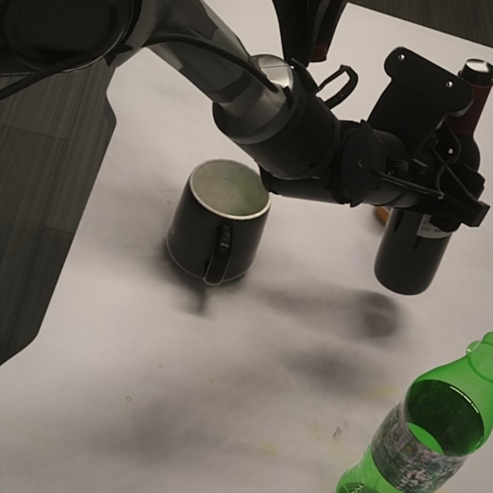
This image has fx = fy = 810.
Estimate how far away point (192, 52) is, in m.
0.413
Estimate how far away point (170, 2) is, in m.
0.379
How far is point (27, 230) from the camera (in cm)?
176.7
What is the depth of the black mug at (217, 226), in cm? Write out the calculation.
Actual span ≈ 12.1 cm
Edges: (198, 277), (242, 162)
Span in the image = sqrt((242 - 198)^2 + (277 - 162)^2) = 123 px
Distance from the camera = focal length * actual span / span in the image = 810 * 12.1 / 123 = 79.7 cm
